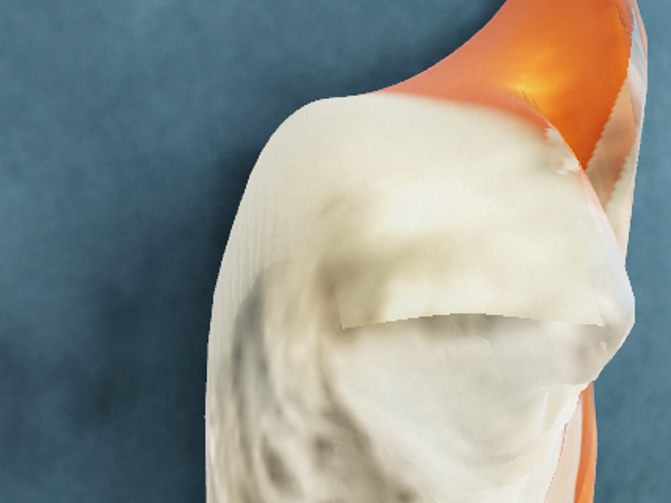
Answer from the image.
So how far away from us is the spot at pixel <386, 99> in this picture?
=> ~6.4 inches
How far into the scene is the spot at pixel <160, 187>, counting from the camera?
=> ~6.9 inches
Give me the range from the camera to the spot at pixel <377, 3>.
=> ~7.3 inches
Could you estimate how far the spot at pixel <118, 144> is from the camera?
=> ~6.8 inches
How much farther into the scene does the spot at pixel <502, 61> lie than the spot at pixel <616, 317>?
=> ~2.0 inches
